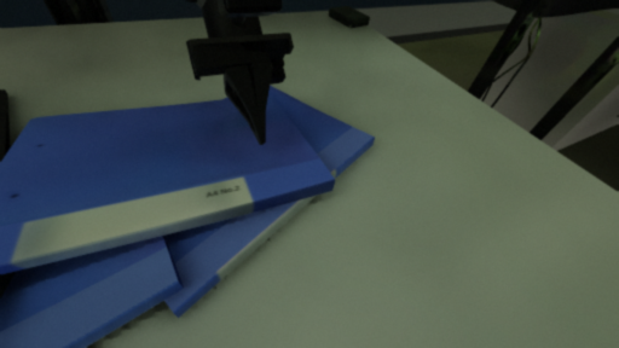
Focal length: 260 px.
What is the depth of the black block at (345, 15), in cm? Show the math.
Physical size: about 10.9 cm
Edges: (331, 8), (365, 25)
Apparent size = sqrt((365 - 331)^2 + (25 - 8)^2) = 38 px
Depth = focal length * physical size / apparent size = 260 * 10.9 / 38 = 74.6 cm
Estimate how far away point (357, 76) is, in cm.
53.1
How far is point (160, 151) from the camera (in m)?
0.295
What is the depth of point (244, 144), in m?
0.324
